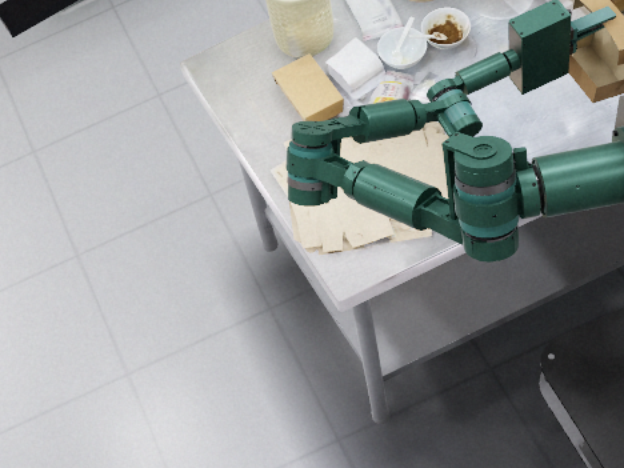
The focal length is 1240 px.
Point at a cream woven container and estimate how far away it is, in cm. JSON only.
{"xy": [306, 27], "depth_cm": 256.0}
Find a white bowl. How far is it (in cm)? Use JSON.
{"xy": [416, 51], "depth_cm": 258.2}
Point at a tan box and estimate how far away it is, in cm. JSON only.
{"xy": [318, 102], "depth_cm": 251.1}
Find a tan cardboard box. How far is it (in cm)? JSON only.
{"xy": [606, 66], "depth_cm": 216.0}
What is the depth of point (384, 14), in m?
2.652
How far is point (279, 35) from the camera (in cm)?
261.2
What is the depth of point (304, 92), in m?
2.531
